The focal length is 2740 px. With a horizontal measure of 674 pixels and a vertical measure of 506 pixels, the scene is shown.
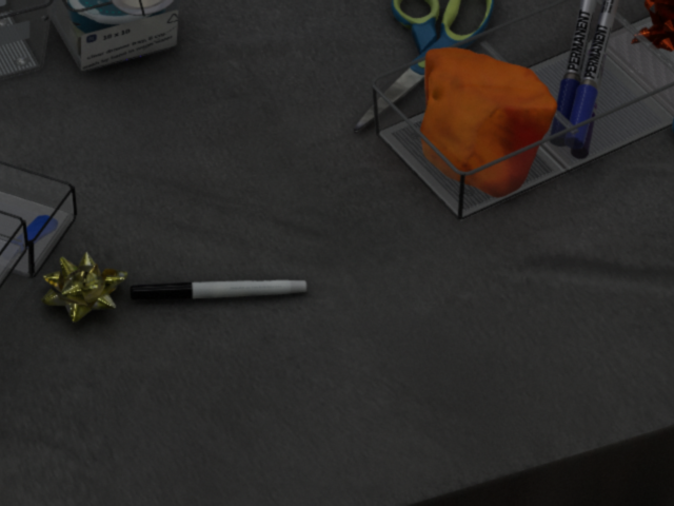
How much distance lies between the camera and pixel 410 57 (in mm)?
2242

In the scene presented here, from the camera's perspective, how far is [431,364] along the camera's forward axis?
6.565 ft

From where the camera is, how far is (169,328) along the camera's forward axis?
201.9cm

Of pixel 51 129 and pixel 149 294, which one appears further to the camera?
pixel 51 129

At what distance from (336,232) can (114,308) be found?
195 mm

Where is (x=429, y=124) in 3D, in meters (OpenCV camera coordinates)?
(0.071, -0.099, 2.126)

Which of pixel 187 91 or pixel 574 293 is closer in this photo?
pixel 574 293

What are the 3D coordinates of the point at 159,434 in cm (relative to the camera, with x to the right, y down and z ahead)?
(-12.6, 12.9, 194.5)

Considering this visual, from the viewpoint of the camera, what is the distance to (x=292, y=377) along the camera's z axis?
1.988 meters

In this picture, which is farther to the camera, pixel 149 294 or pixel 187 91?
pixel 187 91

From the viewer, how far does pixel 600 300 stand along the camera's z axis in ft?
6.731

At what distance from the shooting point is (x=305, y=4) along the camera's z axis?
90.02 inches

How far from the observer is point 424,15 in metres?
2.280

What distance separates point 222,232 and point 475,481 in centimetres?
30.4

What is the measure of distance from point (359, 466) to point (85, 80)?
0.457m

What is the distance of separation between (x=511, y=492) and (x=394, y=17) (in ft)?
1.636

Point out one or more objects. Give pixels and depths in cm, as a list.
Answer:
- gold ribbon bow (77, 284): 200.3 cm

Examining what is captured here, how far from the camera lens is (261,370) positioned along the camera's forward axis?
6.535 ft
